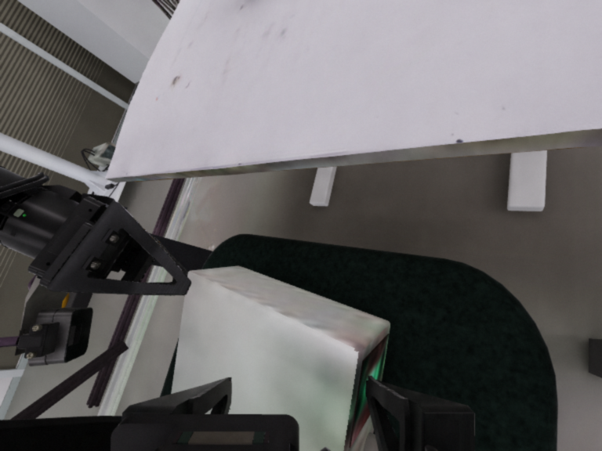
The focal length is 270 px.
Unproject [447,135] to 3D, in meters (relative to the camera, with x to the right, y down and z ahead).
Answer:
(0.092, -0.056, 0.168)

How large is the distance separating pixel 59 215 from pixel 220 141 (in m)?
0.167

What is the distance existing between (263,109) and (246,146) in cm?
4.4

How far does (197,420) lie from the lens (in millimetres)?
102

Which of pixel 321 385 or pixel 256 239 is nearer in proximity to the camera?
pixel 321 385

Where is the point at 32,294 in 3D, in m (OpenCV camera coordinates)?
(-0.204, 0.052, 0.202)

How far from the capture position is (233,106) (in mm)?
317

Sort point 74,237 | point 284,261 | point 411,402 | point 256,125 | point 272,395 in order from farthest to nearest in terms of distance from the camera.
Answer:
point 284,261, point 256,125, point 272,395, point 74,237, point 411,402

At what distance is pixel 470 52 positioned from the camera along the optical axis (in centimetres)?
17.3

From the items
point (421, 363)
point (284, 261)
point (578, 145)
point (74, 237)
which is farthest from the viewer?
point (284, 261)

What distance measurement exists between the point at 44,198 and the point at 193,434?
23.5cm

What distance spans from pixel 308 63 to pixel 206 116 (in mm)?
157

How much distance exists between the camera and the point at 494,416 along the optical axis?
20.0 cm

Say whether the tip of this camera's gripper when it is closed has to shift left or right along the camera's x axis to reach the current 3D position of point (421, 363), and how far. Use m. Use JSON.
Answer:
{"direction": "right", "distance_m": 0.107}

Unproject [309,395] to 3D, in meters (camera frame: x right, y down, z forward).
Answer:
(0.006, 0.117, 0.183)

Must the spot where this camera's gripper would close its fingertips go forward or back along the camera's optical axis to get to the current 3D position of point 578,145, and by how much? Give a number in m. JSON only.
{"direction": "back", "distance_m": 0.037}

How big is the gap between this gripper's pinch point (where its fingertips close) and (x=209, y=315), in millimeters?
117

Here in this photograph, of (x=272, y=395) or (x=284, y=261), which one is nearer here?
(x=272, y=395)

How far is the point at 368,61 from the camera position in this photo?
8.59 inches

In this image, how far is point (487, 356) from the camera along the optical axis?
0.213 metres

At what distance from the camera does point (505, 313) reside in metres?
0.218

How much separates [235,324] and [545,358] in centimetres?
24.7

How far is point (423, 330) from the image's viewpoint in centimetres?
24.2

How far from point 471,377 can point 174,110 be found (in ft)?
1.599

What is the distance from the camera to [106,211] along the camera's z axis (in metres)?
0.188

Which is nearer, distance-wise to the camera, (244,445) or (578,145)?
(244,445)

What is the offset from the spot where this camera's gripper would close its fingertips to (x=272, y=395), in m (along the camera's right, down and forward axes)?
(-0.020, 0.020, 0.022)
